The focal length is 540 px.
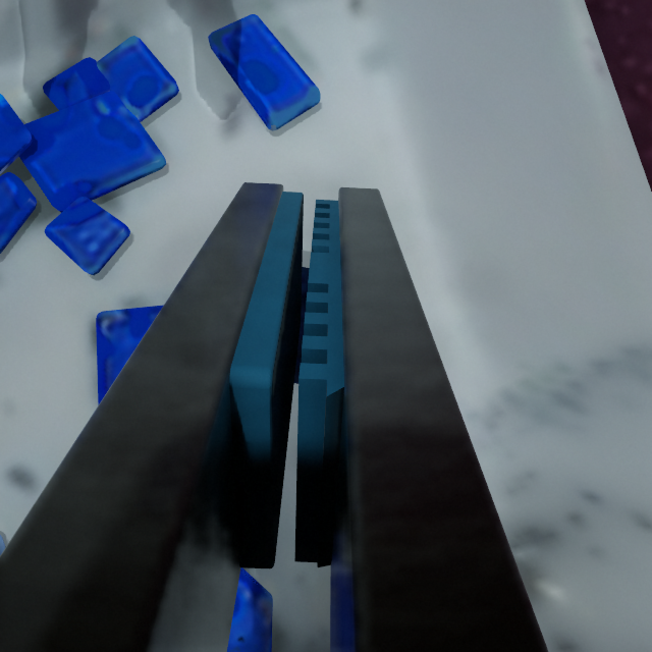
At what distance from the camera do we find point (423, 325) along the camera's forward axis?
0.04 metres

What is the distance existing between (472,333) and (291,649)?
57mm

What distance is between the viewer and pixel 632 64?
0.10 m

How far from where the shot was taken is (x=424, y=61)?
0.09m

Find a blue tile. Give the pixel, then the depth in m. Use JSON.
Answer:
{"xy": [112, 156], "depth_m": 0.091}

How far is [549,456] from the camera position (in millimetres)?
82

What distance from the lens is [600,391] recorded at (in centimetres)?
7.8

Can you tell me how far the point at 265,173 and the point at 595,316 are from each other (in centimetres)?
5.8

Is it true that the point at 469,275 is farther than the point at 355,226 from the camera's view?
Yes

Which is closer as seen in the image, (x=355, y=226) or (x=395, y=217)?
(x=355, y=226)

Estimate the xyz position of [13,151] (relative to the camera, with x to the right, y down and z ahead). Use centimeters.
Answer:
(-5.1, -2.9, 8.8)

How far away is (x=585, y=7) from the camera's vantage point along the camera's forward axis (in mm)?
81

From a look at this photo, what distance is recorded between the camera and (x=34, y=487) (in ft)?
0.28

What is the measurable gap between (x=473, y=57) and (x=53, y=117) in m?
0.07

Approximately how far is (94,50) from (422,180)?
0.06 metres

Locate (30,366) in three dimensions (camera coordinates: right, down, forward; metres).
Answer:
(-0.049, 0.007, 0.089)

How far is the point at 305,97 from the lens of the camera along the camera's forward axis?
9.3cm
